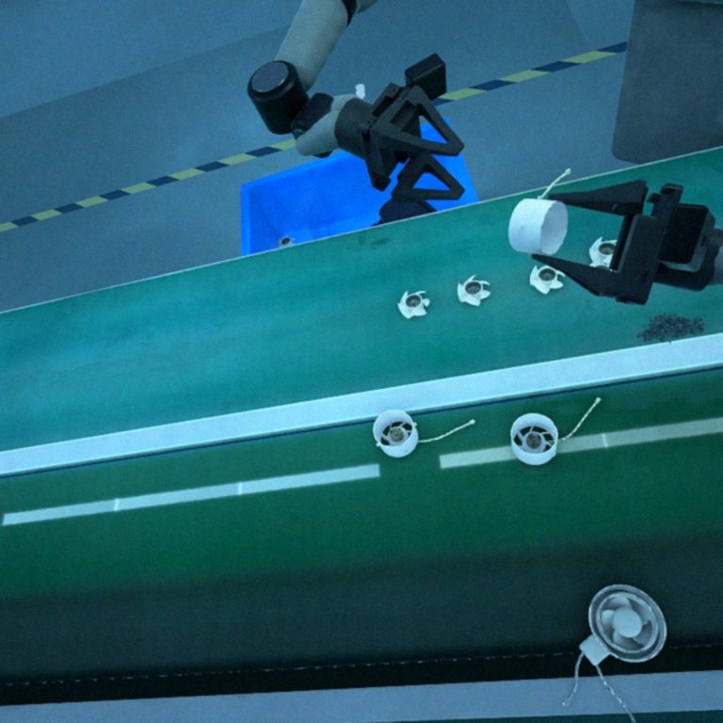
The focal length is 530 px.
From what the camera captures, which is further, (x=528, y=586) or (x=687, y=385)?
(x=687, y=385)

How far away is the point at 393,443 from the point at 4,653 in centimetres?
55.8

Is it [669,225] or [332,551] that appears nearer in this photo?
[669,225]

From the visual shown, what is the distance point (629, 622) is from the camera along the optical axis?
1.602 feet

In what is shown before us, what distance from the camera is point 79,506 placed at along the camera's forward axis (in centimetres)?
74.8

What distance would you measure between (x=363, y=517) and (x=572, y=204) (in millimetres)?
410

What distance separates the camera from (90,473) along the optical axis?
2.533ft

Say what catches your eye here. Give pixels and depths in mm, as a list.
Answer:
- open fan [623, 614]: 493 mm
- white fan housing [536, 235]: 484 mm
- white fan blade [407, 303]: 750 mm

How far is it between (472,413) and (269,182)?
75.8 centimetres

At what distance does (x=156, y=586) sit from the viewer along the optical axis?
659mm

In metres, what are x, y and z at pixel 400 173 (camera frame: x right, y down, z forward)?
(0.045, -0.216, 0.608)

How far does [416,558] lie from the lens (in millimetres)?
593

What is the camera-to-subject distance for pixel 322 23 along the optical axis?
64.5 cm

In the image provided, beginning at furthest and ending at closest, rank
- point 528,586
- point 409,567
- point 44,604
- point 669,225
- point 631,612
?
point 44,604
point 409,567
point 528,586
point 631,612
point 669,225

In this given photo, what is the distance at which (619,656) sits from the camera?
0.492 meters

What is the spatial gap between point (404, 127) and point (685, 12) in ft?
1.505

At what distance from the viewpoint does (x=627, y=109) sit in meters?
0.830

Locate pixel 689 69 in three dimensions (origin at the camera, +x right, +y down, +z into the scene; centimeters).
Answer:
(45.2, -40.3, 72.9)
